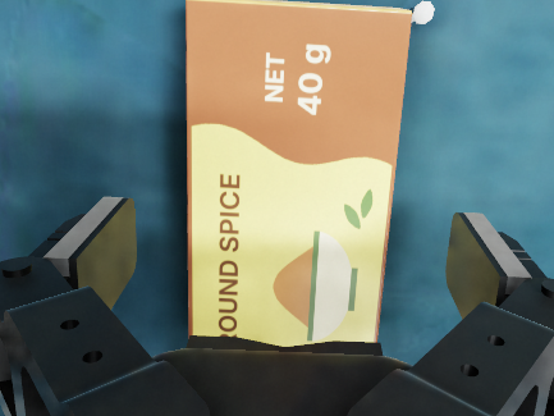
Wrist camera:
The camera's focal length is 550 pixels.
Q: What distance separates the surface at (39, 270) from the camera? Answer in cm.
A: 10.7 centimeters
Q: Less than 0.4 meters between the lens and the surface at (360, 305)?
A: Yep
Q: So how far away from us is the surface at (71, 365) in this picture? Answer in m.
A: 0.075 meters
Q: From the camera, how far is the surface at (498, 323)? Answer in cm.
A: 8.4 centimeters
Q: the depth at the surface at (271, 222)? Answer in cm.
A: 16.2 centimeters
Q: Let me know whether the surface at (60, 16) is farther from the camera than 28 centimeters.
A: Nope
